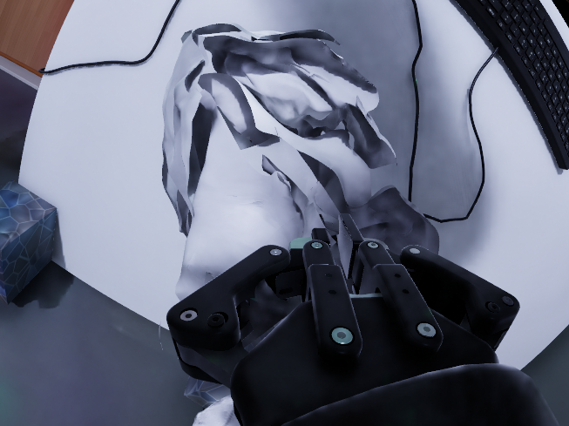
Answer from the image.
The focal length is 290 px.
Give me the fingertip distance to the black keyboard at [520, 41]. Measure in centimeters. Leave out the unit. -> 35.7
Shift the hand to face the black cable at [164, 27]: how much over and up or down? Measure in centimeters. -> left by 14.8 and up by 16.3
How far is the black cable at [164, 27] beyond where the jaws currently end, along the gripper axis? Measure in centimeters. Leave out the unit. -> 15.4
